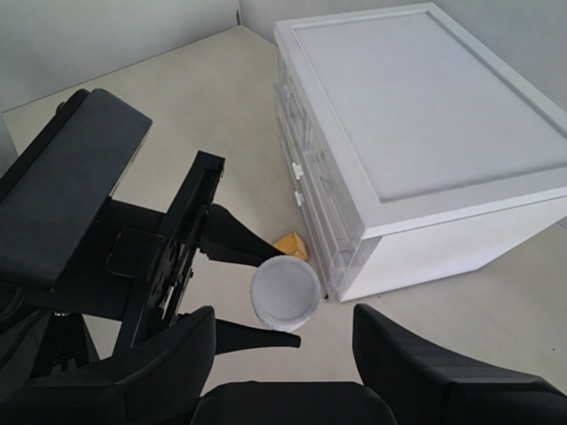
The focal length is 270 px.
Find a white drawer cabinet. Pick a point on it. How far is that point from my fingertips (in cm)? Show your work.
Where the fingertips would meet: pixel (283, 324), depth ≈ 11.9 cm
White drawer cabinet: pixel (434, 185), depth ≈ 23.1 cm
Ahead = object depth − fingertip depth = 23.1 − 11.9 = 11.2 cm
Right of the fingertips ≈ 12.9 cm
Down from the fingertips ≈ -7.2 cm
Total distance = √(ahead² + right² + down²) = √(11.2² + 12.9² + (-7.2)²) = 18.5 cm
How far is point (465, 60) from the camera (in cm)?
33.2
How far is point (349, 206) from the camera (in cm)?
22.9
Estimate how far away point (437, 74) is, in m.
0.317
